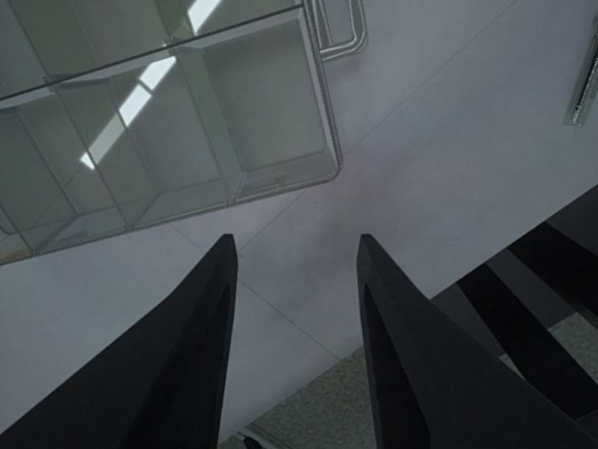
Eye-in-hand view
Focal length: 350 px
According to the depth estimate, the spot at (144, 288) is 9 in from the camera.
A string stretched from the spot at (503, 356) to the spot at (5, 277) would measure 49 in.
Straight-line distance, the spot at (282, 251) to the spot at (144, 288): 4 in.
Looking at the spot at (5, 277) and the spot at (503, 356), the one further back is the spot at (503, 356).
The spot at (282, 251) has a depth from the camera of 8 in.
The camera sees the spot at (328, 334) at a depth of 9 in.
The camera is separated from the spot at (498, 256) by 25 in.
